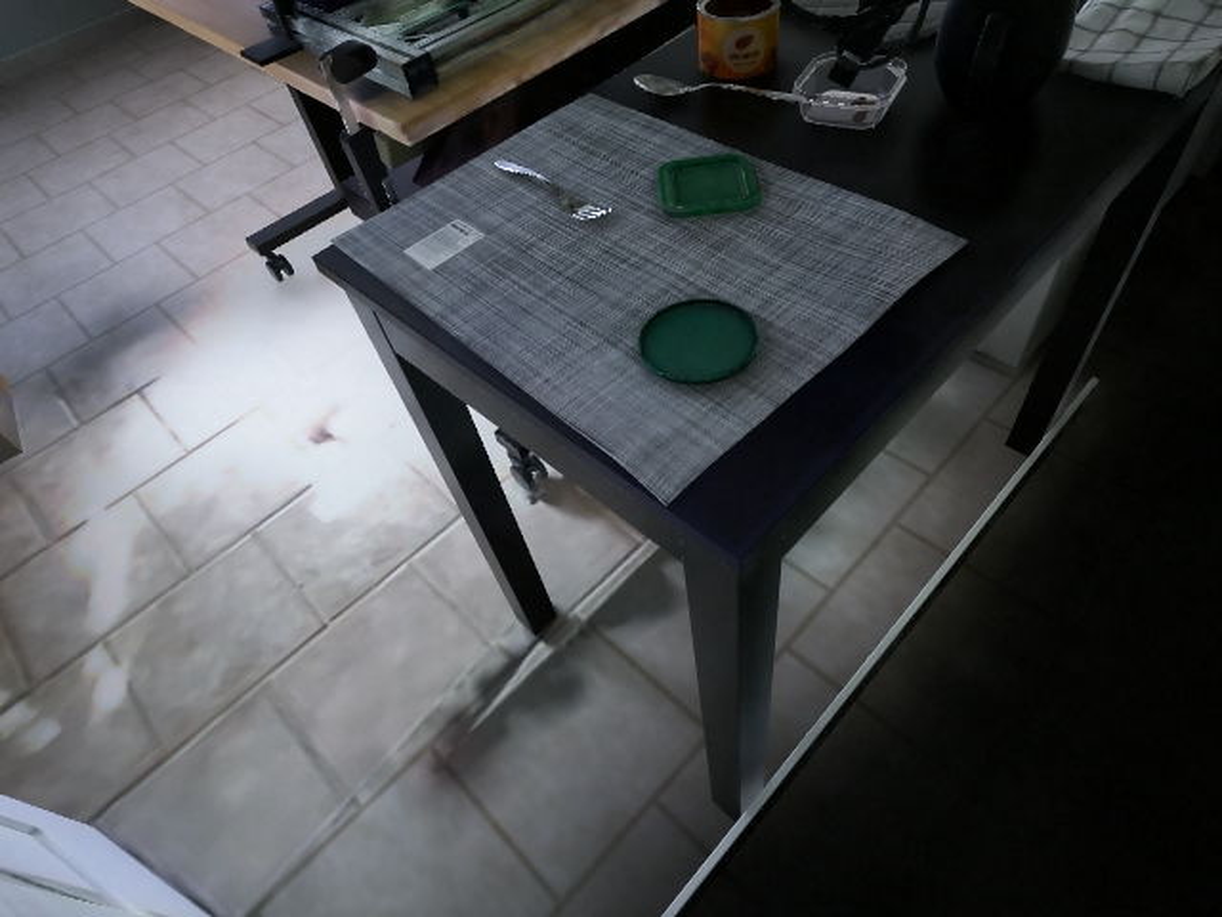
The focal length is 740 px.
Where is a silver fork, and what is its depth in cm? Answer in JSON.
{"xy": [583, 207], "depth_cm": 66.3}
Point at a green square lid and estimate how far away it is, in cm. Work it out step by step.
Location: (734, 180)
Edge pixels: (658, 191), (757, 179)
Apparent size = √((757 − 658)² + (191 − 179)²) = 100 px
Real size ≈ 8.7 cm
Depth = focal length × real size ÷ apparent size = 740 × 8.7 ÷ 100 = 64.4 cm
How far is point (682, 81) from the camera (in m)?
0.799
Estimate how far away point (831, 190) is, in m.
0.631
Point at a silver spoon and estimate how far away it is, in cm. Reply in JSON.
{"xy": [657, 85], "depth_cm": 78.7}
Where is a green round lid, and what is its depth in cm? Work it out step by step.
Location: (682, 342)
Edge pixels: (637, 341), (759, 341)
Apparent size = 759 − 637 = 122 px
Real size ≈ 8.8 cm
Depth = focal length × real size ÷ apparent size = 740 × 8.8 ÷ 122 = 53.4 cm
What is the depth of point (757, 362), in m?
0.517
